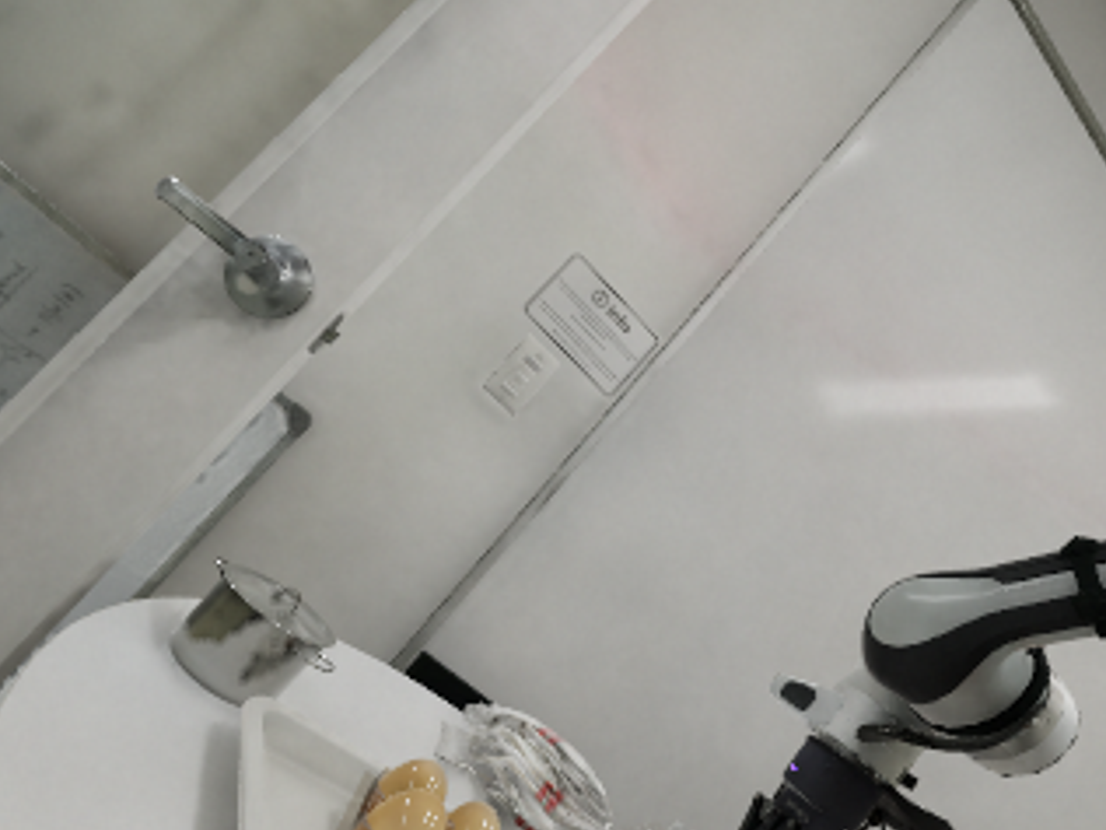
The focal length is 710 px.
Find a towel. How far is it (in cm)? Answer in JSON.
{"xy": [523, 726], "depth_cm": 76.2}
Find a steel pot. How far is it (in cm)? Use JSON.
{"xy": [222, 635], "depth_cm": 49.1}
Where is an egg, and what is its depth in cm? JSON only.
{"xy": [414, 821], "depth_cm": 39.0}
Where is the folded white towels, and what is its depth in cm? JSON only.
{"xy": [558, 824], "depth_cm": 72.4}
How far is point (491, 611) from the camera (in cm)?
118.2
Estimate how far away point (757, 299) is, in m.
1.275
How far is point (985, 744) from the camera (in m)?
0.495
